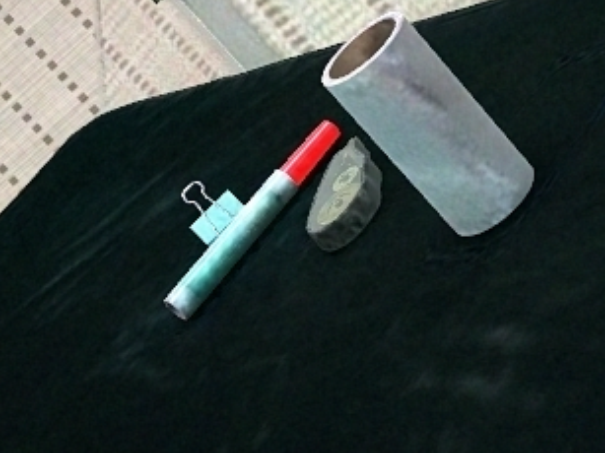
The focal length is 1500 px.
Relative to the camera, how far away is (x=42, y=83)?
1.72 m

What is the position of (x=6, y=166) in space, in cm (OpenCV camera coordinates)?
(-34.2, -6.9, 175.6)

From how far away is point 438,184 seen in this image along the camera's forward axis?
66.6 cm

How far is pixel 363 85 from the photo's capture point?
642 millimetres

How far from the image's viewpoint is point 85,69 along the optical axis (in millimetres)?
1716

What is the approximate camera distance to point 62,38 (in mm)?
1696

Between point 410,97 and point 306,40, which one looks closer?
point 410,97

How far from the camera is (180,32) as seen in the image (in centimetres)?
170.9

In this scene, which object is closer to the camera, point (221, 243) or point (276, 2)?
point (221, 243)

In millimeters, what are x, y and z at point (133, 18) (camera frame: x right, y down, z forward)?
(-189, -232, 1695)

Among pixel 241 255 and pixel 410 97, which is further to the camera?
pixel 241 255

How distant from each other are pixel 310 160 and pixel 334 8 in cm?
34.4

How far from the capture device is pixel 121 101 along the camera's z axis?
173.7 centimetres

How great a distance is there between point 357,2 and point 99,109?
2.021 ft

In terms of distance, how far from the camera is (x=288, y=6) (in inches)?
46.72

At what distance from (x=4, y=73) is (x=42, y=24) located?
73 mm

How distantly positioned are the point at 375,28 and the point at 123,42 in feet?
3.50

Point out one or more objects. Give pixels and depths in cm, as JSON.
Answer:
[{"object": "cardboard roll", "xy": [424, 148], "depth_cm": 65.6}, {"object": "light blue binder clip", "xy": [215, 225], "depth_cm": 90.8}]
